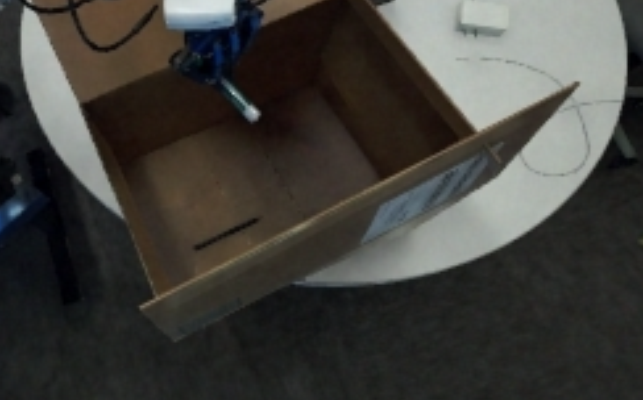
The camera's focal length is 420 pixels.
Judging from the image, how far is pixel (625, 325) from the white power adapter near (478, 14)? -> 46.7 inches
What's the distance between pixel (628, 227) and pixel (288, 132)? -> 56.7 inches
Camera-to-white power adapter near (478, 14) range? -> 41.0 inches
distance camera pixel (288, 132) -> 34.4 inches
